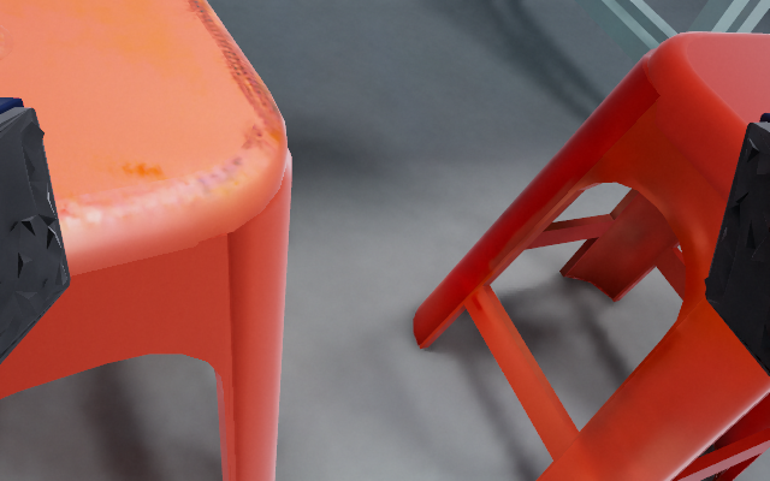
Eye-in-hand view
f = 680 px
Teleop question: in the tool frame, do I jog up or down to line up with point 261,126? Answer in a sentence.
To aim directly at point 261,126, the end effector must shift, in its own frame, down.
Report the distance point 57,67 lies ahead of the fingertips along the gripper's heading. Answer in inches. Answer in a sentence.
Looking down the gripper's axis, the fingertips are behind point 57,67 by 10.3 inches.
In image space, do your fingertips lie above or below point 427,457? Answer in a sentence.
The fingertips appear above point 427,457 in the camera image.
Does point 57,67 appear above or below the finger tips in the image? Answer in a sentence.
In the image, point 57,67 is above the finger tips.
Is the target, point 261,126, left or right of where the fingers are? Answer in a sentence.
From the hand's current position, point 261,126 is to the left.
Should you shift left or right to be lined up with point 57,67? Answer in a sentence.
Point 57,67 is positioned to the gripper's left.
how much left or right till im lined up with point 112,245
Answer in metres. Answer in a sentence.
The lateral offset of point 112,245 from the gripper fingertips is 0.123 metres left.
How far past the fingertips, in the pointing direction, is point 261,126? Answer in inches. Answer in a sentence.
Depth-wise, along the approach, point 261,126 lies in front of the fingers by 10.5 inches.
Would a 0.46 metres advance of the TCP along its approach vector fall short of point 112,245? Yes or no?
No.
